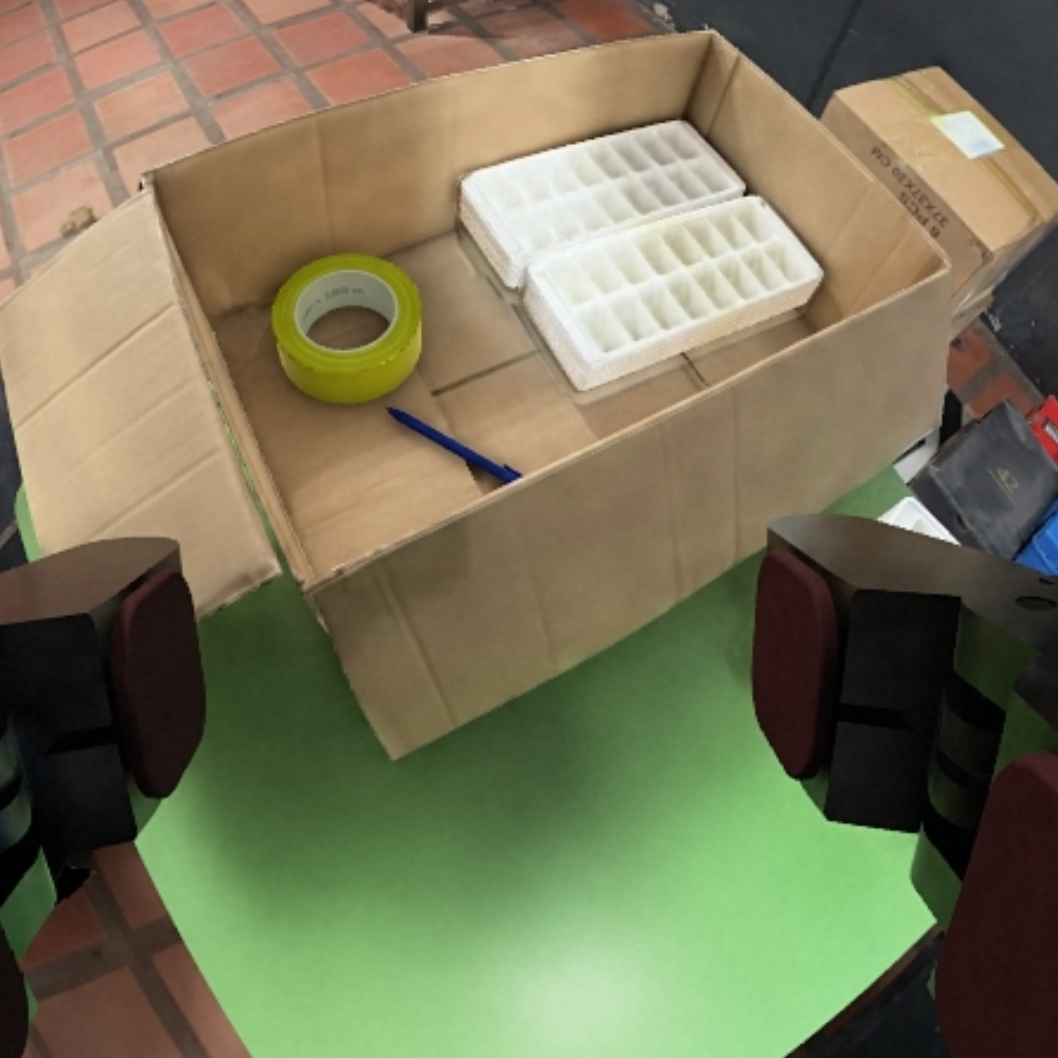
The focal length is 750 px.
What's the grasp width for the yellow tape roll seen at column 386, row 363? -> approximately 109 millimeters
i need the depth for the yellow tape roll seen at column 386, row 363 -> approximately 525 millimeters
